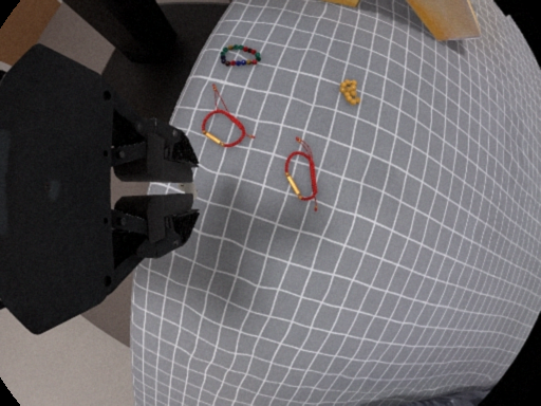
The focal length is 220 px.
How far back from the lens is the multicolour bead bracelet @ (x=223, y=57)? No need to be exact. Approximately 33 cm.
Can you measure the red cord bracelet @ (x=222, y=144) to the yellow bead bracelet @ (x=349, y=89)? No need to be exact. Approximately 23 cm.
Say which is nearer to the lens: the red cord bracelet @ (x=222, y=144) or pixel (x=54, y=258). Pixel (x=54, y=258).
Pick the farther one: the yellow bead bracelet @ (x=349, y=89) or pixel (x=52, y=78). The yellow bead bracelet @ (x=349, y=89).
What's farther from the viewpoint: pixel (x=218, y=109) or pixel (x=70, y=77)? Pixel (x=218, y=109).
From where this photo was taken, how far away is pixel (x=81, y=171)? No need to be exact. Approximately 5 cm.
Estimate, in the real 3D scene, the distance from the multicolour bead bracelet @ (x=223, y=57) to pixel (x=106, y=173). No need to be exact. Approximately 36 cm.
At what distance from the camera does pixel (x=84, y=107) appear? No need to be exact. Approximately 5 cm.
